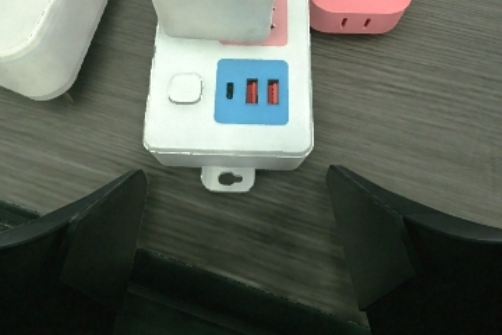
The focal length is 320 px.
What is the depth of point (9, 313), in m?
0.068
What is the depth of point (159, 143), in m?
0.144
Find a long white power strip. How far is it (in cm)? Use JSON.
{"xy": [191, 78], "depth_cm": 15.1}
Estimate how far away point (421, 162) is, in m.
0.170
